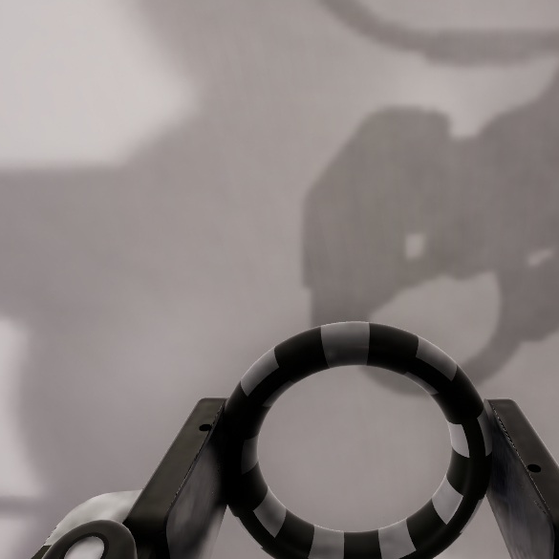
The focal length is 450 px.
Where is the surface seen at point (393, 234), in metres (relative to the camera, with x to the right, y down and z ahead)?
(0.035, -0.014, 0.135)

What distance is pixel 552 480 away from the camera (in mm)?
75

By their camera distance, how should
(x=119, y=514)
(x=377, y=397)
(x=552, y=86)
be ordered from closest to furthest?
(x=119, y=514), (x=552, y=86), (x=377, y=397)

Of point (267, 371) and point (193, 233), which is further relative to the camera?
point (193, 233)

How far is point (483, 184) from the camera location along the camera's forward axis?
0.416 feet

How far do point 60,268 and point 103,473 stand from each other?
71 mm

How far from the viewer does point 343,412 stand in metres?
0.152

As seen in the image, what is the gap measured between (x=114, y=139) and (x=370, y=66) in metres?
0.080

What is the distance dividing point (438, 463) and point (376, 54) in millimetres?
131

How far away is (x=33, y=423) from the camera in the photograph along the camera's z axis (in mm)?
172

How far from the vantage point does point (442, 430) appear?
14.8cm

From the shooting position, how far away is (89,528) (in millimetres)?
72

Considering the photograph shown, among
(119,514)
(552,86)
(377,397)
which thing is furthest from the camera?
(377,397)

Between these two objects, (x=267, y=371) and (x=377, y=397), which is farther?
(x=377, y=397)

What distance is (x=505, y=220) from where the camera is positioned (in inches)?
5.05

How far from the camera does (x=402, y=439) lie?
0.496 feet

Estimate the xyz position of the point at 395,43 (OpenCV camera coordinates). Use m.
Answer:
(0.034, -0.069, 0.121)

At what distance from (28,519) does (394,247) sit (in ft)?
0.510

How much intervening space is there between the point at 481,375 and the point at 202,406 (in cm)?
8.8

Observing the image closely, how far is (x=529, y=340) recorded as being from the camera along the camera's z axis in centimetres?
13.6

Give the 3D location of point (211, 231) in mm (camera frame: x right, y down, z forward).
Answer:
(-20, -16, 145)

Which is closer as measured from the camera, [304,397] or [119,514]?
[119,514]
